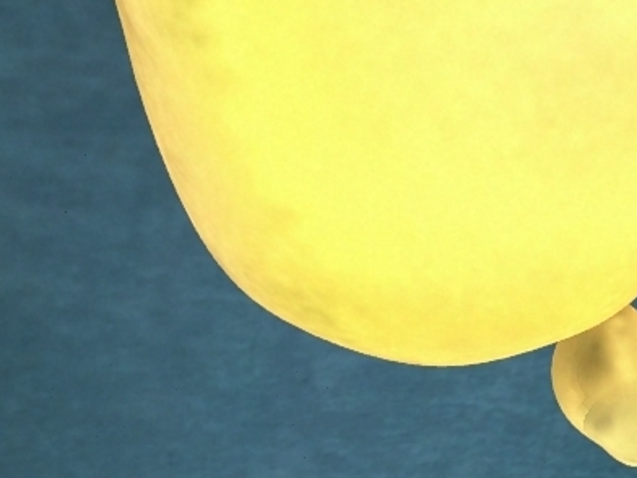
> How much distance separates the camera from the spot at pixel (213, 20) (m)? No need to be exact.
0.13 metres
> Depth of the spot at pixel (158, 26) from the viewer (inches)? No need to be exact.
5 inches
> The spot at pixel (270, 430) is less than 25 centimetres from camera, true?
Nope
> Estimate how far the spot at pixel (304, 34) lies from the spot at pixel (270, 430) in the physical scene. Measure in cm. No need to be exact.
22 centimetres
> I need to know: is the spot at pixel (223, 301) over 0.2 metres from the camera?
Yep
